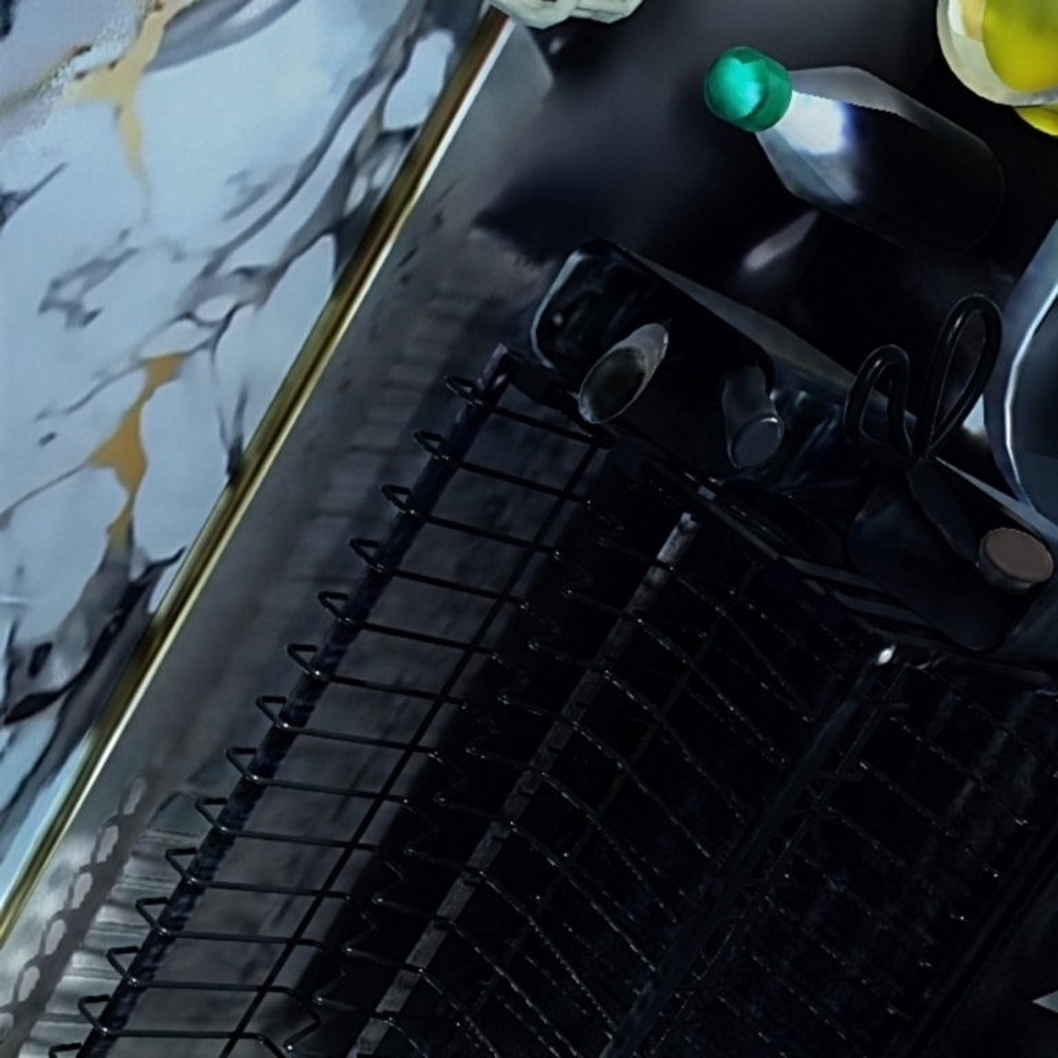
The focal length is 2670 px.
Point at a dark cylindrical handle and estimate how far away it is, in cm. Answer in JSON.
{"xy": [745, 380], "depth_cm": 102.1}
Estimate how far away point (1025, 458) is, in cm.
128.9
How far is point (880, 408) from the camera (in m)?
1.136
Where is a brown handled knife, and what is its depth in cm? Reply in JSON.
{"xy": [999, 548], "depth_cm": 97.8}
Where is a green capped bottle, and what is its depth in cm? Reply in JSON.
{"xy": [890, 148], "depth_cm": 120.2}
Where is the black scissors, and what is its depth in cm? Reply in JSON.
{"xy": [926, 442], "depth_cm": 105.3}
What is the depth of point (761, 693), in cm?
133.9
